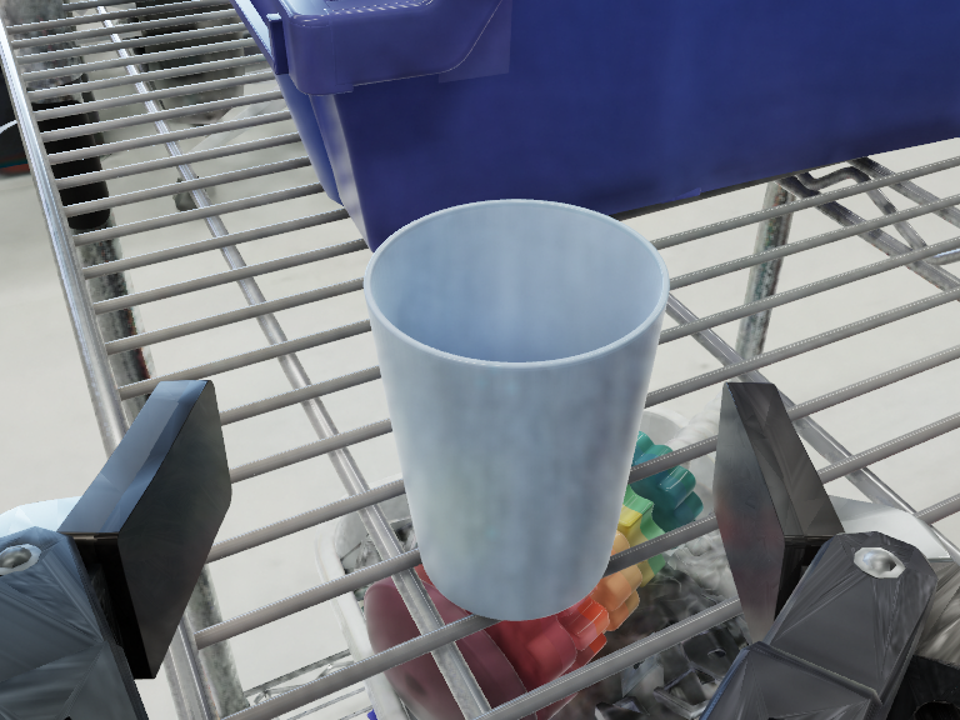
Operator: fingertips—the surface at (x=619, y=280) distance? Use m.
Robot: ~0.040 m.
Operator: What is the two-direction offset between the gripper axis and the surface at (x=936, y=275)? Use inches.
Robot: Right by 5.9 in, down by 1.9 in.
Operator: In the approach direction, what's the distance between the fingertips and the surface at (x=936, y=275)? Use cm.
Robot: ~17.4 cm.
